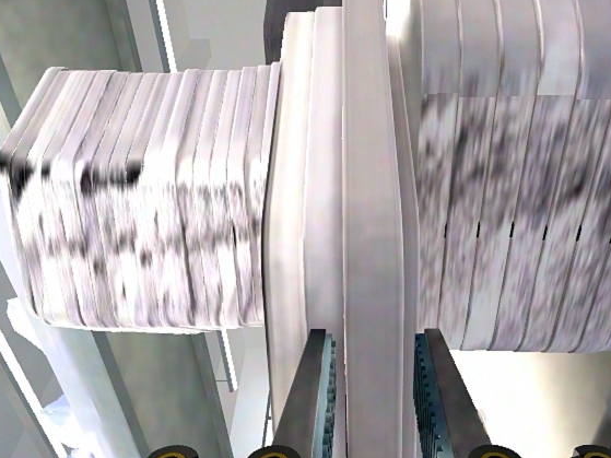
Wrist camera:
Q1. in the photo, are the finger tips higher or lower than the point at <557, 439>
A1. Higher

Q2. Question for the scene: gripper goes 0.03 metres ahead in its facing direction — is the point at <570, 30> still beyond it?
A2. Yes

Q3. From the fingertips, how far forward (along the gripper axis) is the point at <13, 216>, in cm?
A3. About 31.0 centimetres

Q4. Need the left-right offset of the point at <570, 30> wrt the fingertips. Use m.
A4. 0.063 metres to the right

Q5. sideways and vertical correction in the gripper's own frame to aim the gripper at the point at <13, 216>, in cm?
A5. 28.9 centimetres to the left, 4.1 centimetres down

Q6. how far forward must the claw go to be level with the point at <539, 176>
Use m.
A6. About 0.048 metres

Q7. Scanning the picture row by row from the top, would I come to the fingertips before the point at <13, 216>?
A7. No

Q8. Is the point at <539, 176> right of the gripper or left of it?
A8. Right

